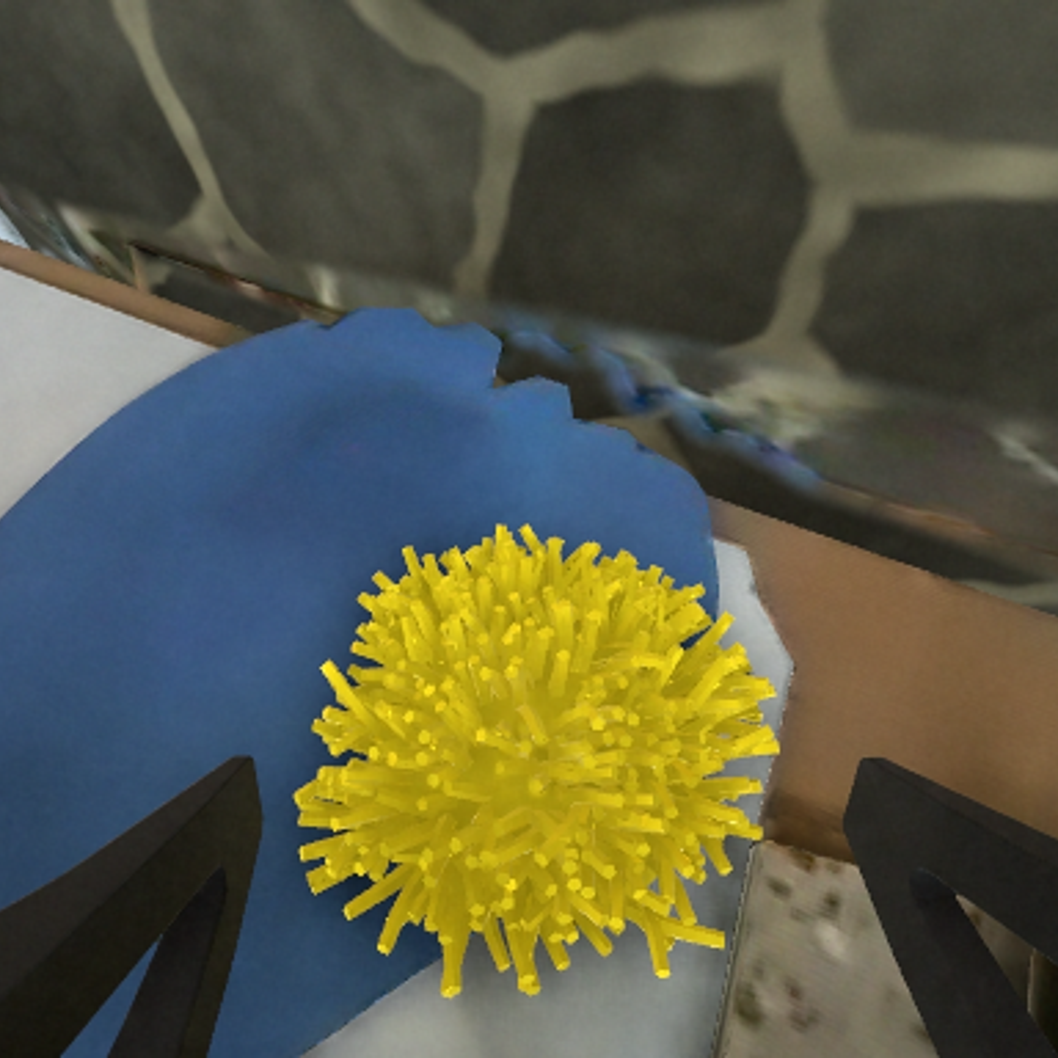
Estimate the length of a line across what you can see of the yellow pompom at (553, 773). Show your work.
Actual span ≈ 8.9 cm
Edge pixels: (311, 725), (743, 811)
Span in pixels = √((743 − 311)² + (811 − 725)²) = 440 px
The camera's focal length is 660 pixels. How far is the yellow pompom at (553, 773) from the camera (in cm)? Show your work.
Distance from the camera = focal length × actual span ÷ span in pixels = 660 × 8.9 ÷ 440 = 13.3 cm
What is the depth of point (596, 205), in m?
0.292
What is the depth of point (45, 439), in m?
0.219
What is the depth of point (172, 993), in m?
0.078
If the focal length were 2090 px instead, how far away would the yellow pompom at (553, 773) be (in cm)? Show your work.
Distance from the camera = focal length × actual span ÷ span in pixels = 2090 × 8.9 ÷ 440 = 42.3 cm
